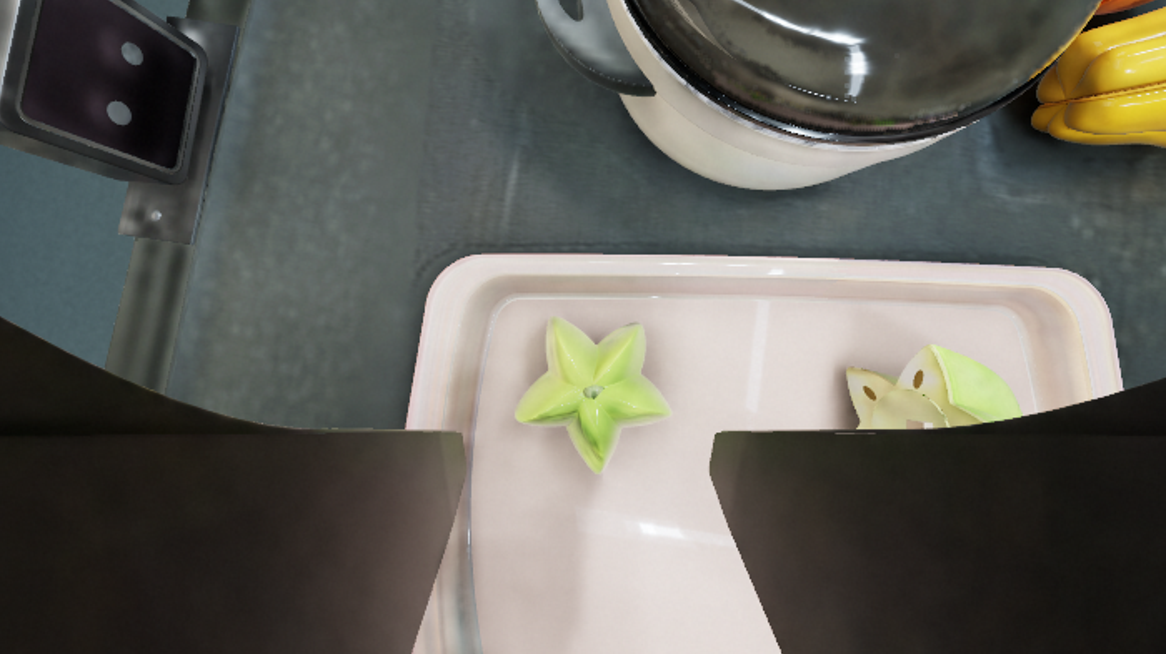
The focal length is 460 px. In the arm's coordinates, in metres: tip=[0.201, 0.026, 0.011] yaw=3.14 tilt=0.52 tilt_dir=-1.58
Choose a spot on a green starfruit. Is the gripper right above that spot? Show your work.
Green starfruit: at (607, 396)
Where the gripper would land: (584, 428)
Error right in the image ≈ 0.006 m
Error up in the image ≈ 0.009 m
Image right, in the arm's axes = (cos(yaw), sin(yaw)) = (cos(3.14), sin(3.14)) = (-1.000, 0.002)
Image up, in the arm's axes = (-sin(yaw), cos(yaw)) = (-0.002, -1.000)
Move = error right × image right + error up × image up = 0.006 × (-1.000, 0.002) + 0.009 × (-0.002, -1.000) = (-0.006, -0.009) m
Goal = tip + move = (0.201, 0.026) + (-0.006, -0.009) = (0.195, 0.017) m
Length of the move = √((-0.006)² + (-0.009)²) = 0.011 m
Lined up (within 0.02 m)? 0.011 < 0.02, so yes
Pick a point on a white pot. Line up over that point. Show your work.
White pot: at (767, 155)
Where the gripper would land: (584, 428)
Error right in the image ≈ 0.045 m
Error up in the image ≈ 0.070 m
Image right, in the arm's axes = (cos(yaw), sin(yaw)) = (cos(3.14), sin(3.14)) = (-1.000, 0.002)
Image up, in the arm's axes = (-sin(yaw), cos(yaw)) = (-0.002, -1.000)
Move = error right × image right + error up × image up = 0.045 × (-1.000, 0.002) + 0.070 × (-0.002, -1.000) = (-0.045, -0.070) m
Goal = tip + move = (0.201, 0.026) + (-0.045, -0.070) = (0.156, -0.044) m
Length of the move = √((-0.045)² + (-0.070)²) = 0.083 m
Already lined up (within 0.02 m)? 0.083 ≥ 0.02, so no
